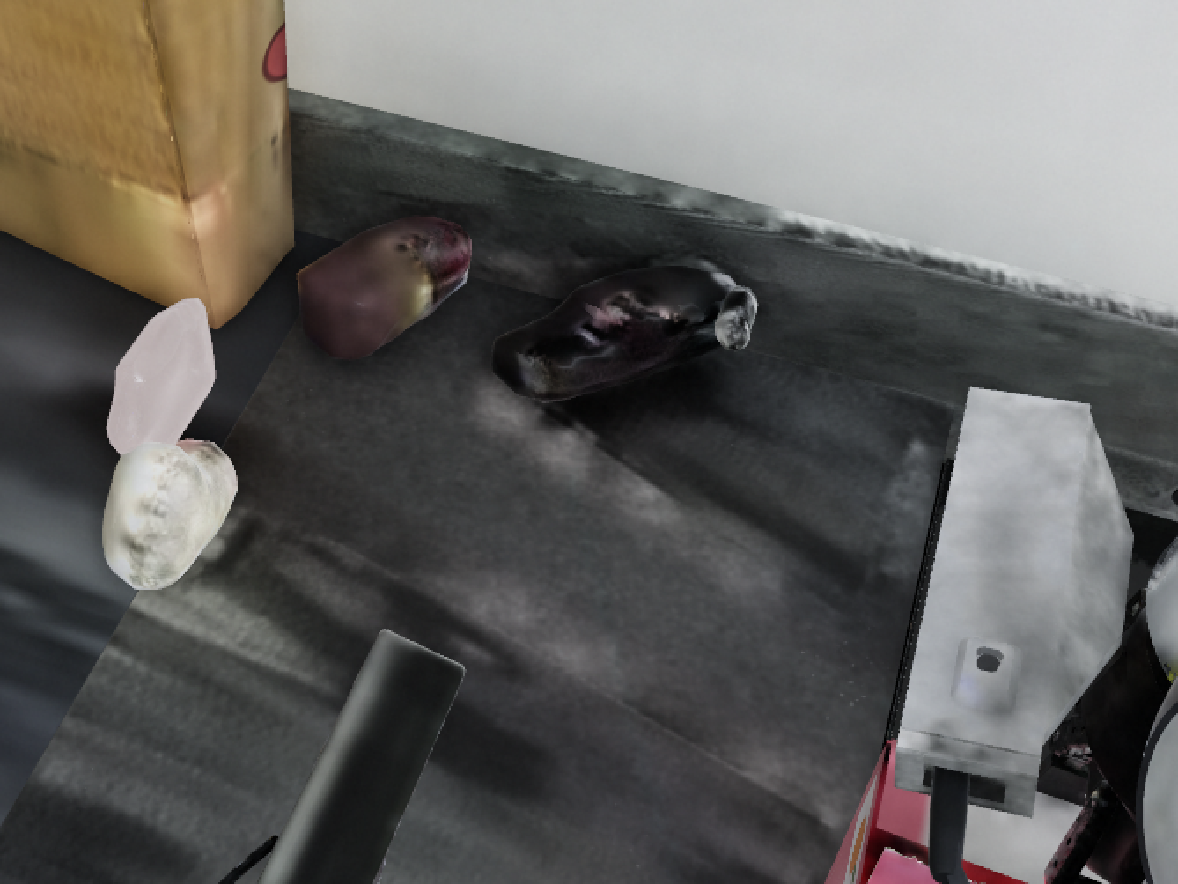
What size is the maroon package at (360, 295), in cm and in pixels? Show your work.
Real span ≈ 11.2 cm
Endpoints: (304, 331), (464, 231)
Apparent span = √((464 − 304)² + (331 − 231)²) = 189 px
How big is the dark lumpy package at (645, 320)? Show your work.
Real span ≈ 15.6 cm
Endpoints: (491, 366), (749, 290)
Apparent span = √((749 − 491)² + (366 − 290)²) = 269 px
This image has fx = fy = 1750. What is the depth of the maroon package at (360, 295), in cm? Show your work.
Distance = focal length × real span ÷ apparent span = 1750 × 11.2 ÷ 189 = 103.7 cm
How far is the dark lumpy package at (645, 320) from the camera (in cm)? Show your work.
Distance = focal length × real span ÷ apparent span = 1750 × 15.6 ÷ 269 = 101.5 cm
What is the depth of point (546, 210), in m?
1.025
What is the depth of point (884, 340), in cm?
100.0
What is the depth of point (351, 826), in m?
0.590
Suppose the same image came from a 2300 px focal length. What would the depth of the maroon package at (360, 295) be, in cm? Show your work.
Distance = focal length × real span ÷ apparent span = 2300 × 11.2 ÷ 189 = 136.3 cm
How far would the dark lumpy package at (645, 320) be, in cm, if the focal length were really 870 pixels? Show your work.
Distance = focal length × real span ÷ apparent span = 870 × 15.6 ÷ 269 = 50.5 cm
